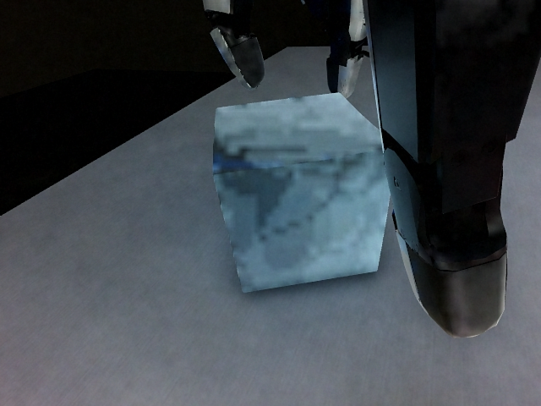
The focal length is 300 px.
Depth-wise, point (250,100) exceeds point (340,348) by 22.8 cm.
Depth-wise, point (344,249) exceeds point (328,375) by 2.0 cm.
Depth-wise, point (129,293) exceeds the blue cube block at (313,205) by 3.0 cm.
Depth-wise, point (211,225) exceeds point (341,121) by 5.1 cm.
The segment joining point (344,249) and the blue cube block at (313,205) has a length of 2.7 cm.
